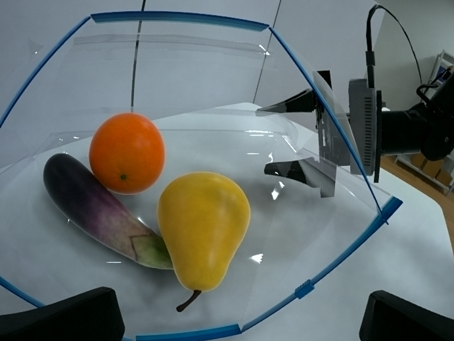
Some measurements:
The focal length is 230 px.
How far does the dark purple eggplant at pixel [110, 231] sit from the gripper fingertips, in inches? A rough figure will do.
about 5 in

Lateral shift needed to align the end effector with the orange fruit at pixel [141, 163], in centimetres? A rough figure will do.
9 cm left

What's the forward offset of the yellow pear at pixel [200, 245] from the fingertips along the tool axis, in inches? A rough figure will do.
about 3 in

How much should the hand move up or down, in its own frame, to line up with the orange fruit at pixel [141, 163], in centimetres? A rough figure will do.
5 cm up

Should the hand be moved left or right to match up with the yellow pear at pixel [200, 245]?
left

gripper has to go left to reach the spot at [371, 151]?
nope

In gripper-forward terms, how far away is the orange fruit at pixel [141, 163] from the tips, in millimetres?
about 111 mm

